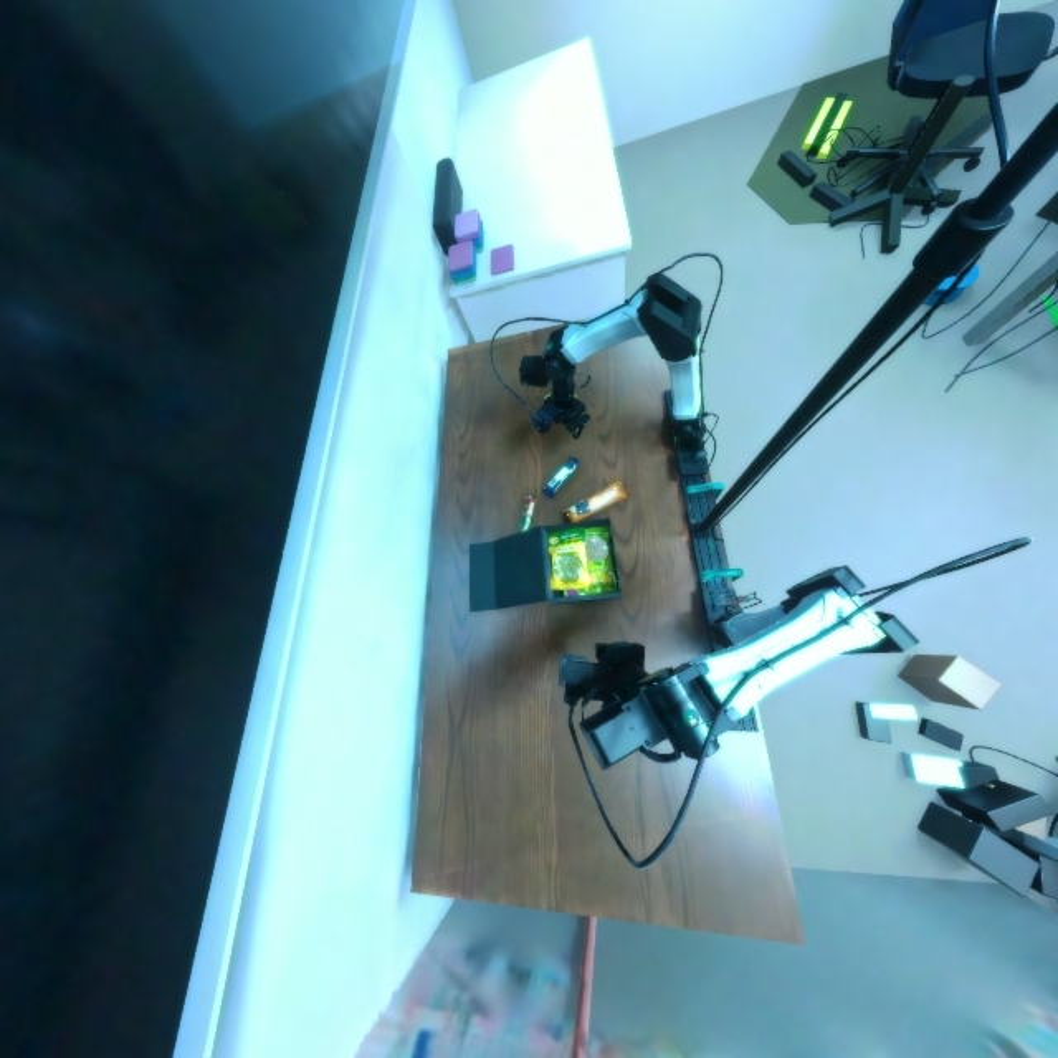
The yellow candy bag at pixel x=566, y=571 is at a depth of 91.5 cm.
Tip to tip, the black box measures about 42.3 cm.
Measured across, the black box comes to 19.9 cm.
